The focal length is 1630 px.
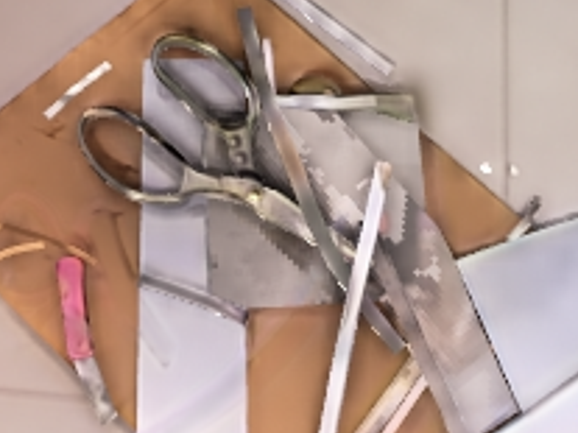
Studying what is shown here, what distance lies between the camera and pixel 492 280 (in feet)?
3.56

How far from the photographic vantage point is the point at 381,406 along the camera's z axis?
3.438ft

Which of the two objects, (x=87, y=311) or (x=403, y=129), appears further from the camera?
(x=403, y=129)

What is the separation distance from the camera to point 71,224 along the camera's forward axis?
42.43 inches

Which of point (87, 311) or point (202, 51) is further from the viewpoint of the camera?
point (202, 51)

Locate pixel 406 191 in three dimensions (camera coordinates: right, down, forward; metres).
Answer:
(0.078, -0.017, 1.105)

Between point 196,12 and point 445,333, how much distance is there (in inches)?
11.34

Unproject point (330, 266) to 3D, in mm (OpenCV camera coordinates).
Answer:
(27, 32, 1056)

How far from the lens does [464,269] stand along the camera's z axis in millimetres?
1085

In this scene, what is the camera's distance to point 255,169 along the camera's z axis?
1084mm

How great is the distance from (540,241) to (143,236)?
263 millimetres

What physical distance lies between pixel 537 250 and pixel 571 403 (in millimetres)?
105

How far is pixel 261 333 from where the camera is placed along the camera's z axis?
1.06 m

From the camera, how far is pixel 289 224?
1069mm

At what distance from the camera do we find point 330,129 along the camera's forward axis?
110.3cm

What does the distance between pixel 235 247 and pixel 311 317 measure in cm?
6.7

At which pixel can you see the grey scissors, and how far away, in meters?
(247, 185), 1.078 meters
